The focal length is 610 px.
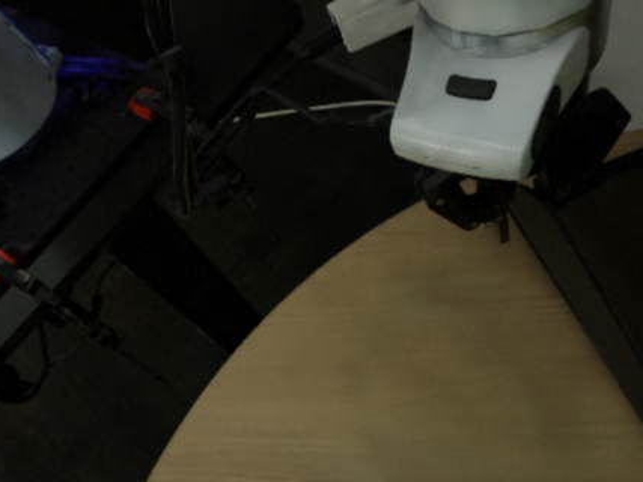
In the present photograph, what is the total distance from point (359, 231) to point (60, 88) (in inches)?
32.47

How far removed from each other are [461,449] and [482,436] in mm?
17

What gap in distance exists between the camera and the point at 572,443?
395 mm

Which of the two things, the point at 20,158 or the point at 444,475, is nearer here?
the point at 444,475

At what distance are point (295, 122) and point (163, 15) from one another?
56.83 inches

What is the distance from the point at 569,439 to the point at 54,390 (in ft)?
4.266

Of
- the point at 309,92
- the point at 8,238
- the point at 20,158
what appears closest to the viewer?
the point at 8,238

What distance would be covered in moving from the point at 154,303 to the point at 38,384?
2.347 ft

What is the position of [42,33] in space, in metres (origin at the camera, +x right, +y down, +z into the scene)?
(-0.345, -0.257, 0.757)

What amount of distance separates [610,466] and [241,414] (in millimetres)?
259

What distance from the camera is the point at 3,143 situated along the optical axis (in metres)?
0.603

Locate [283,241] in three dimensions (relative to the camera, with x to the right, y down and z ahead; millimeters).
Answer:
(-90, 2, 1448)

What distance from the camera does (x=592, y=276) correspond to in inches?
14.58

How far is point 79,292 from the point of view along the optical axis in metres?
1.541

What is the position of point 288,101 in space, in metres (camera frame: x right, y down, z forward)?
(-0.020, -0.082, 0.359)

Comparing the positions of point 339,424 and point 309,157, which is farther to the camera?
point 309,157

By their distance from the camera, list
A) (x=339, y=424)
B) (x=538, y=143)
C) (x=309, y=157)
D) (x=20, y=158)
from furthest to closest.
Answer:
1. (x=309, y=157)
2. (x=20, y=158)
3. (x=339, y=424)
4. (x=538, y=143)

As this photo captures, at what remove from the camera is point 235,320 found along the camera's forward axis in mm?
946

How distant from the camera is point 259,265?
4.700ft

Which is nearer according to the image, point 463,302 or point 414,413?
point 414,413

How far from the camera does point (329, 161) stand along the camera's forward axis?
5.032 feet

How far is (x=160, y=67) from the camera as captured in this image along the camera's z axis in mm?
208

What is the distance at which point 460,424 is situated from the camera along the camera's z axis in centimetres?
42.0
